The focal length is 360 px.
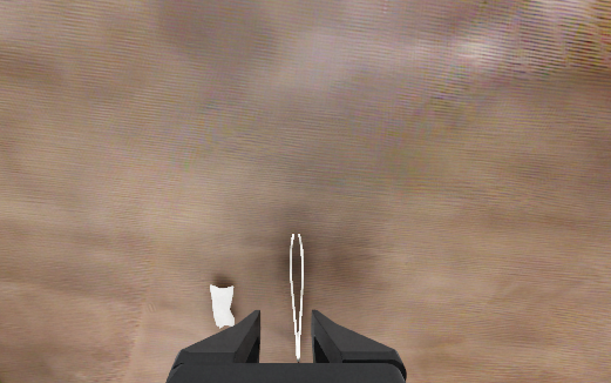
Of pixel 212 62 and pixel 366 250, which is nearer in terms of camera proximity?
pixel 212 62

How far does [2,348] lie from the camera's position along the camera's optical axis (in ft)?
0.686

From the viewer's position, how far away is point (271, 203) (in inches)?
7.85

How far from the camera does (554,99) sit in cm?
19.6

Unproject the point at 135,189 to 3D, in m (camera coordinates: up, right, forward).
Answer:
(0.001, -0.094, 0.192)

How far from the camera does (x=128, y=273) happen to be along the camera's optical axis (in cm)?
20.3

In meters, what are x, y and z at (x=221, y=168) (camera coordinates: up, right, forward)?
(0.013, -0.046, 0.193)

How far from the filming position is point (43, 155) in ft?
0.605

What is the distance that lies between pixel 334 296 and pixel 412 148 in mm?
96

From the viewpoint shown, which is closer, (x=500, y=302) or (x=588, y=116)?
(x=588, y=116)

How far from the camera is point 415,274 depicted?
215 mm

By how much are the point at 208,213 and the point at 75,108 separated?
0.287 feet

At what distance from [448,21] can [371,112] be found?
0.185 ft

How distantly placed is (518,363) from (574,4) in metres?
0.206

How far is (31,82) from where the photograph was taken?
0.577 ft

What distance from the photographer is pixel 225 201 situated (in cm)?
19.7

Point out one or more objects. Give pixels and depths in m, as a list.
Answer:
- white strip (222, 298): 0.205 m
